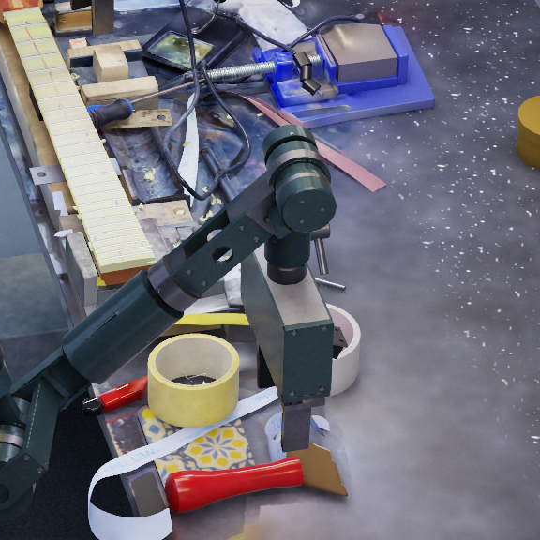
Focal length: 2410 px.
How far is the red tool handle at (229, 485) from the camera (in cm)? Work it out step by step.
Actual size ≈ 13.3 cm
Edge pixels: (166, 493), (303, 476)
Apparent size = √((303 − 166)² + (493 − 476)²) = 138 px
Depth = focal length × actual size ÷ apparent size = 2410 × 13.3 ÷ 138 = 232.3 cm
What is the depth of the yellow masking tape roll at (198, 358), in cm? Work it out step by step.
Actual size ≈ 8.9 cm
Edge pixels: (148, 380), (239, 380)
Apparent size = 239 − 148 = 91 px
Depth = focal length × actual size ÷ apparent size = 2410 × 8.9 ÷ 91 = 235.7 cm
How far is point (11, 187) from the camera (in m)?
3.588
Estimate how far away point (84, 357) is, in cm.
204.3
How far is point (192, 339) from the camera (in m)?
2.389
